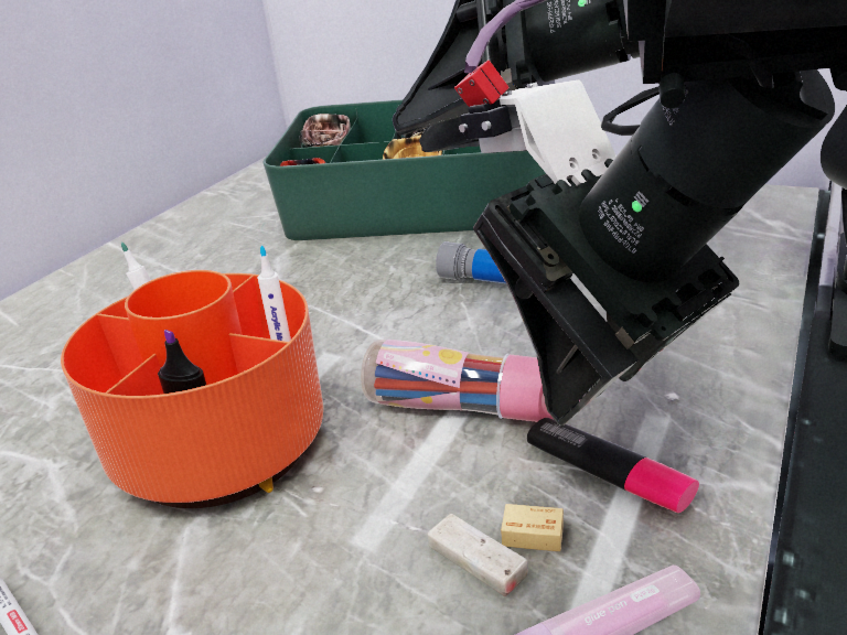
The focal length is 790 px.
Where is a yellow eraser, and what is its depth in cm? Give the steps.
Position in the image: (522, 523)
Edge pixels: (501, 524), (562, 530)
Apparent size = √((562 - 501)² + (530 - 524)²) = 61 px
True size ≈ 3.3 cm
Depth = focal length · true size / apparent size = 790 · 3.3 / 61 = 42.7 cm
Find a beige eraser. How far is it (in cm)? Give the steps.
Position in the image: (470, 551)
Edge pixels: (435, 525), (521, 582)
Apparent size = √((521 - 435)² + (582 - 525)²) = 103 px
True size ≈ 5.6 cm
Depth = focal length · true size / apparent size = 790 · 5.6 / 103 = 43.0 cm
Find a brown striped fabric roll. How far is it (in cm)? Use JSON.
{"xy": [318, 131], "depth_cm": 95.8}
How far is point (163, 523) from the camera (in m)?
0.475
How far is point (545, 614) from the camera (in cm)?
39.2
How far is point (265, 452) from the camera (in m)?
0.465
